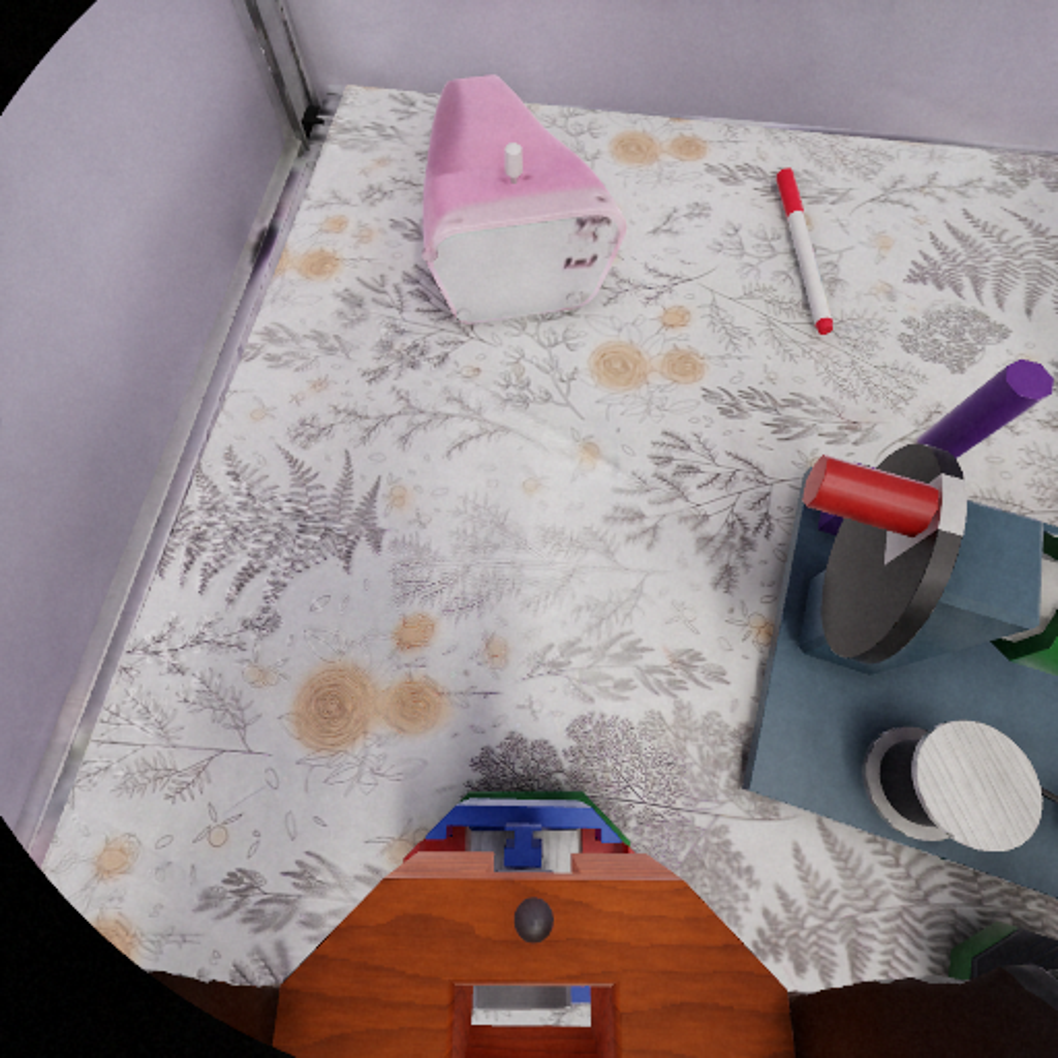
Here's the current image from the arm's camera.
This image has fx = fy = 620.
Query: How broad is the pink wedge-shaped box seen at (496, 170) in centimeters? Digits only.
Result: 10
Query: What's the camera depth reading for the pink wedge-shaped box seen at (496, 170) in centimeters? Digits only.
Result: 36
